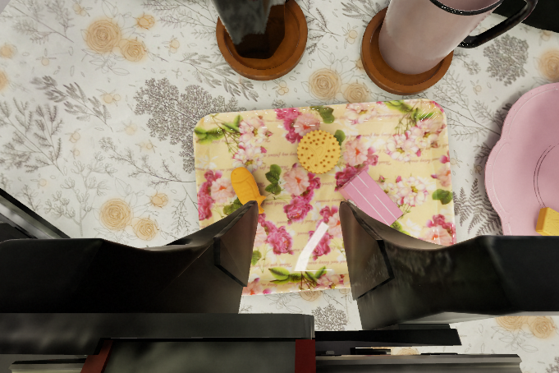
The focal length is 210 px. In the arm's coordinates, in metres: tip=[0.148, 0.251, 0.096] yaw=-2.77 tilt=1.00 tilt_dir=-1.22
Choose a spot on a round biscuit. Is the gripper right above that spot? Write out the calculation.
Round biscuit: pixel (310, 152)
Where the gripper would land: (297, 201)
Offset right in the picture: about 0.016 m
Offset up in the picture: about 0.058 m
Picture right, in the arm's axes = (cos(yaw), sin(yaw)) = (cos(-2.77), sin(-2.77)) = (-0.932, -0.363)
Picture up, in the arm's axes = (-sin(yaw), cos(yaw)) = (0.363, -0.932)
Move = offset right * picture right + offset up * picture up = 0.016 * (-0.932, -0.363) + 0.058 * (0.363, -0.932) = (0.006, -0.060) m
New position = tip + move = (0.148, 0.251) + (0.006, -0.060) = (0.154, 0.191) m
Distance to move = sqrt(0.006^2 + (-0.060)^2) = 0.060 m
Lined up (within 0.02 m)? 0.060 >= 0.02, so no
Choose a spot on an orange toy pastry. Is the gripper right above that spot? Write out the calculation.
Orange toy pastry: pixel (244, 185)
Where the gripper would land: (297, 201)
Offset right in the picture: about -0.061 m
Offset up in the picture: about 0.020 m
Picture right, in the arm's axes = (cos(yaw), sin(yaw)) = (cos(-2.77), sin(-2.77)) = (-0.932, -0.363)
Picture up, in the arm's axes = (-sin(yaw), cos(yaw)) = (0.363, -0.932)
Move = offset right * picture right + offset up * picture up = -0.061 * (-0.932, -0.363) + 0.020 * (0.363, -0.932) = (0.064, 0.004) m
New position = tip + move = (0.148, 0.251) + (0.064, 0.004) = (0.212, 0.255) m
Distance to move = sqrt(0.064^2 + 0.004^2) = 0.064 m
Lined up (within 0.02 m)? 0.064 >= 0.02, so no
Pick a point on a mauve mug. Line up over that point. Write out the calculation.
Mauve mug: pixel (419, 37)
Where the gripper would land: (297, 201)
Offset right in the picture: about 0.119 m
Offset up in the picture: about 0.154 m
Picture right, in the arm's axes = (cos(yaw), sin(yaw)) = (cos(-2.77), sin(-2.77)) = (-0.932, -0.363)
Picture up, in the arm's axes = (-sin(yaw), cos(yaw)) = (0.363, -0.932)
Move = offset right * picture right + offset up * picture up = 0.119 * (-0.932, -0.363) + 0.154 * (0.363, -0.932) = (-0.055, -0.187) m
New position = tip + move = (0.148, 0.251) + (-0.055, -0.187) = (0.093, 0.064) m
Distance to move = sqrt((-0.055)^2 + (-0.187)^2) = 0.195 m
Lined up before moving (within 0.02 m)? 0.195 >= 0.02, so no
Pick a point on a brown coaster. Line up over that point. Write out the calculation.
Brown coaster: pixel (268, 71)
Where the gripper would land: (297, 201)
Offset right in the picture: about -0.032 m
Offset up in the picture: about 0.157 m
Picture right, in the arm's axes = (cos(yaw), sin(yaw)) = (cos(-2.77), sin(-2.77)) = (-0.932, -0.363)
Picture up, in the arm's axes = (-sin(yaw), cos(yaw)) = (0.363, -0.932)
Move = offset right * picture right + offset up * picture up = -0.032 * (-0.932, -0.363) + 0.157 * (0.363, -0.932) = (0.087, -0.135) m
New position = tip + move = (0.148, 0.251) + (0.087, -0.135) = (0.235, 0.116) m
Distance to move = sqrt(0.087^2 + (-0.135)^2) = 0.161 m
Lined up before moving (within 0.02 m)? 0.161 >= 0.02, so no
